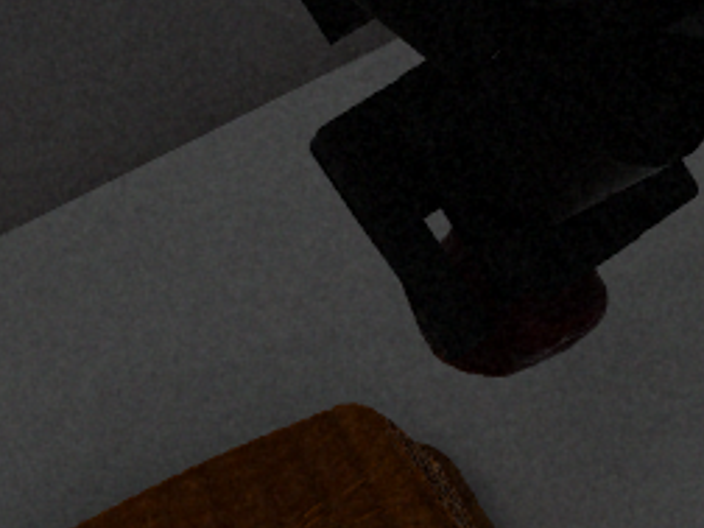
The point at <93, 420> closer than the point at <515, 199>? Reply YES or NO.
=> NO
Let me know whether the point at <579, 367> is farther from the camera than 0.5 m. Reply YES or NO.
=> YES
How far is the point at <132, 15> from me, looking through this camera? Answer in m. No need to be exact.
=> approximately 1.21 m
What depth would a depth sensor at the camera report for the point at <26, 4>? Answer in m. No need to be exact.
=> approximately 1.17 m
